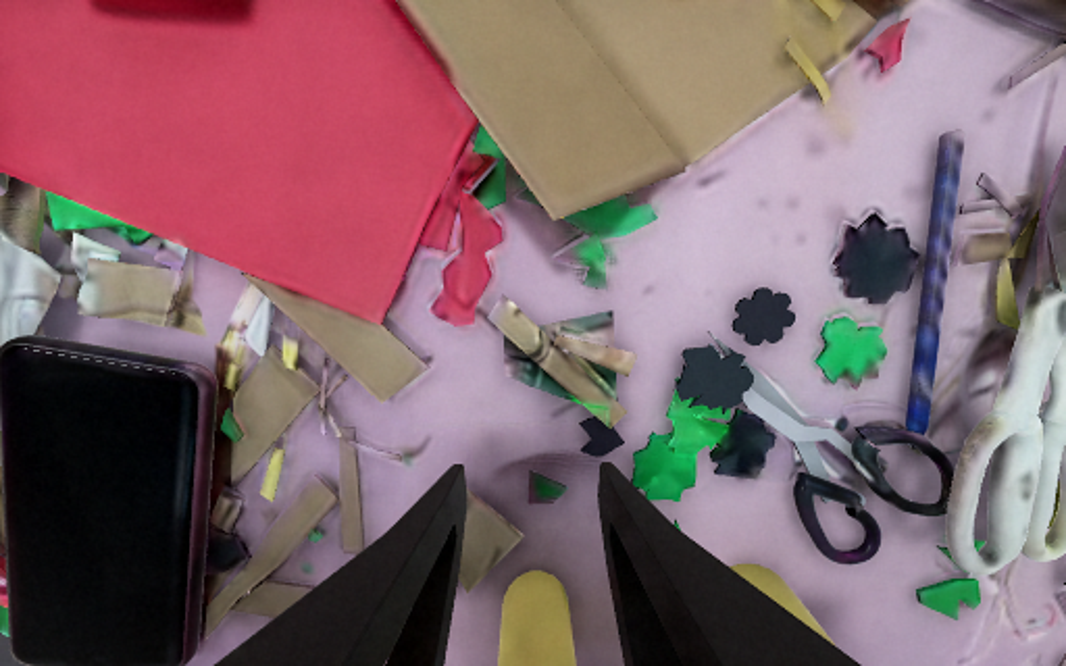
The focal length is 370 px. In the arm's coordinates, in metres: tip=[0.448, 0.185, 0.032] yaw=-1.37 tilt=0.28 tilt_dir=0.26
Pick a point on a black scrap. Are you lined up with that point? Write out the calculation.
Black scrap: pixel (602, 436)
Where the gripper would land: (534, 395)
Error right in the image ≈ 0.033 m
Error up in the image ≈ -0.021 m
Image right, in the arm's axes = (cos(yaw), sin(yaw)) = (cos(-1.37), sin(-1.37)) = (0.199, -0.980)
Image up, in the arm's axes = (-sin(yaw), cos(yaw)) = (0.980, 0.199)
Move = error right * image right + error up * image up = 0.033 * (0.199, -0.980) + (-0.021) * (0.980, 0.199) = (-0.014, -0.037) m
Goal = tip + move = (0.448, 0.185) + (-0.014, -0.037) = (0.434, 0.148) m
Distance to move = sqrt((-0.014)^2 + (-0.037)^2) = 0.040 m
Lined up (within 0.02 m)? 0.040 >= 0.02, so no
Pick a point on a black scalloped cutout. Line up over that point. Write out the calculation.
Black scalloped cutout: pixel (865, 254)
Where the gripper would land: (534, 395)
Error right in the image ≈ 0.157 m
Error up in the image ≈ 0.067 m
Image right, in the arm's axes = (cos(yaw), sin(yaw)) = (cos(-1.37), sin(-1.37)) = (0.199, -0.980)
Image up, in the arm's axes = (-sin(yaw), cos(yaw)) = (0.980, 0.199)
Move = error right * image right + error up * image up = 0.157 * (0.199, -0.980) + 0.067 * (0.980, 0.199) = (0.097, -0.141) m
Goal = tip + move = (0.448, 0.185) + (0.097, -0.141) = (0.545, 0.044) m
Distance to move = sqrt(0.097^2 + (-0.141)^2) = 0.171 m
Lined up before moving (within 0.02 m)? 0.171 >= 0.02, so no
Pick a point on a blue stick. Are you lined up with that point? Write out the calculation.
Blue stick: pixel (942, 209)
Where the gripper would land: (534, 395)
Error right in the image ≈ 0.185 m
Error up in the image ≈ 0.086 m
Image right, in the arm's axes = (cos(yaw), sin(yaw)) = (cos(-1.37), sin(-1.37)) = (0.199, -0.980)
Image up, in the arm's axes = (-sin(yaw), cos(yaw)) = (0.980, 0.199)
Move = error right * image right + error up * image up = 0.185 * (0.199, -0.980) + 0.086 * (0.980, 0.199) = (0.121, -0.164) m
Goal = tip + move = (0.448, 0.185) + (0.121, -0.164) = (0.569, 0.021) m
Distance to move = sqrt(0.121^2 + (-0.164)^2) = 0.204 m
Lined up (within 0.02 m)? 0.204 >= 0.02, so no
